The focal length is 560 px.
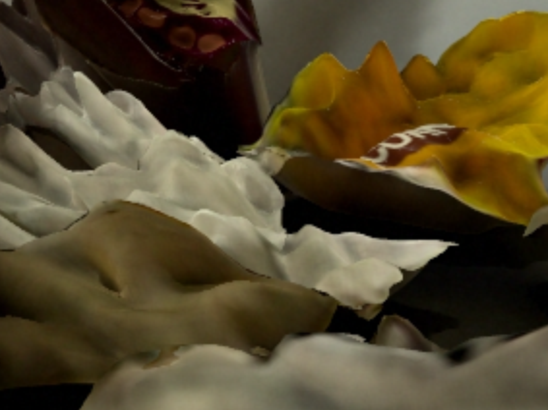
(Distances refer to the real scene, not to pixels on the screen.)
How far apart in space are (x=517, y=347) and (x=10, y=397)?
84 mm

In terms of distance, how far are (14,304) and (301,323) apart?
0.047 meters

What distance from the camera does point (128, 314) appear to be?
77mm

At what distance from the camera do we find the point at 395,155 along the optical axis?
0.187m

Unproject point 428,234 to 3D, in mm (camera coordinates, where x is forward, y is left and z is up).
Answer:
(223, -57, -12)

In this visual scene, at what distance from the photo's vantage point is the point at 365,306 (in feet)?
0.353

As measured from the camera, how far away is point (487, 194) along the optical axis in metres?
0.188

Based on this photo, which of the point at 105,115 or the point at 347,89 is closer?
the point at 105,115

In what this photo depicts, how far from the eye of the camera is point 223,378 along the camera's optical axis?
61 millimetres

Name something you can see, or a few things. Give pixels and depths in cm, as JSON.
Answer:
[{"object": "brown paper wad", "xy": [68, 294], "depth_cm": 8.5}, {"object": "yellow snack wrapper", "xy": [365, 144], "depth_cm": 23.5}, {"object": "small tissue", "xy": [351, 254], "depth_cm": 14.8}]

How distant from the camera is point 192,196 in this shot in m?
0.142

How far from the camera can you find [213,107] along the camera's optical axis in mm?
258

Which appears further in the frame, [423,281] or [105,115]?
[105,115]

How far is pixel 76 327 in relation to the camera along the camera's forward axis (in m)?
0.081

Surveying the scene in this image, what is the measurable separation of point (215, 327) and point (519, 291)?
11.6 centimetres

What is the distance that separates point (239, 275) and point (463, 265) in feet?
0.367

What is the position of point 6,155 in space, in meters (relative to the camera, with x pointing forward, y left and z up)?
(0.150, 0.074, 0.014)

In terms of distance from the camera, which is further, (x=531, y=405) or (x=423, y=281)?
(x=423, y=281)
